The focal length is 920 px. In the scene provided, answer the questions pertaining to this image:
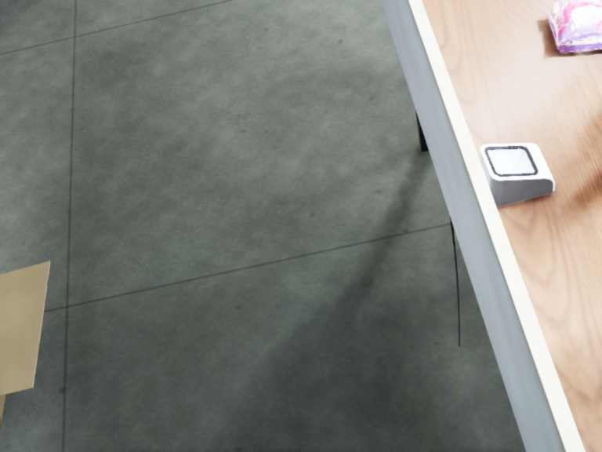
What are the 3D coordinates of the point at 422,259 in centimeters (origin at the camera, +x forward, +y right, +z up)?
(255.1, 33.7, -9.3)

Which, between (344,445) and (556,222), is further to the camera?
(344,445)

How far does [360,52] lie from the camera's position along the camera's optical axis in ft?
10.12

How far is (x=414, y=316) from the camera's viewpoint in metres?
2.45

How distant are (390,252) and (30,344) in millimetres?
1003

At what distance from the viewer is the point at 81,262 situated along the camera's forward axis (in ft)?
9.06

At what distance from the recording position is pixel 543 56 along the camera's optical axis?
1.91 m

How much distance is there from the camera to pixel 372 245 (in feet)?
8.56

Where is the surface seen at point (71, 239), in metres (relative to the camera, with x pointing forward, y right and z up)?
(2.822, -0.705, -0.042)

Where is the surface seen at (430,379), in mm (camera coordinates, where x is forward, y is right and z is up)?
(2331, 330, -389)

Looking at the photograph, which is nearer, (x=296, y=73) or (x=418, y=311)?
(x=418, y=311)

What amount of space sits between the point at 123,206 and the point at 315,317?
76.2 cm

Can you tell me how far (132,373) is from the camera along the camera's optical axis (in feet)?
8.20

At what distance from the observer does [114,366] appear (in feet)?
8.27

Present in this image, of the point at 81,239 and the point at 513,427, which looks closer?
the point at 513,427

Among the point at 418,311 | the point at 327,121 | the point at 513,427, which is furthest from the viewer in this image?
the point at 327,121

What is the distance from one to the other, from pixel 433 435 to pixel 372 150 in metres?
0.95

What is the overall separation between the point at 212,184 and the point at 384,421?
96.8 centimetres

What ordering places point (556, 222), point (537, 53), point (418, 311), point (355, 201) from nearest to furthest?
point (556, 222), point (537, 53), point (418, 311), point (355, 201)

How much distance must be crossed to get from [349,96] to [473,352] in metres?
1.01

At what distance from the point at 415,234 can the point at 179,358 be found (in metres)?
0.74

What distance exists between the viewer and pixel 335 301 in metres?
2.52

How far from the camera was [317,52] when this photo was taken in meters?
3.12
